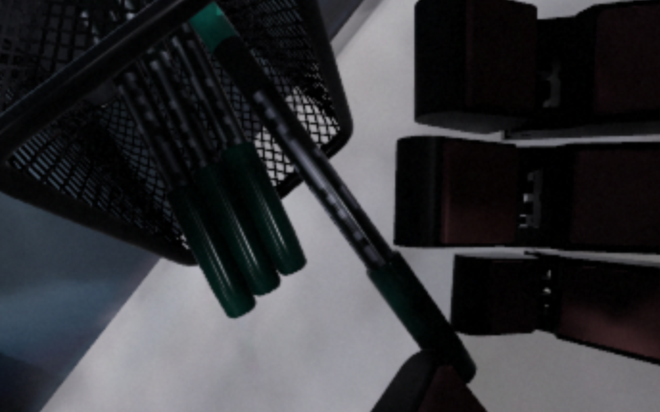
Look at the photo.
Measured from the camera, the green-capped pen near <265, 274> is 0.126 m away.
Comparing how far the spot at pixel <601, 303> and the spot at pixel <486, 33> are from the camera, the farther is the spot at pixel <601, 303>.
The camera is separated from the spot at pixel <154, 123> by 0.126 m.
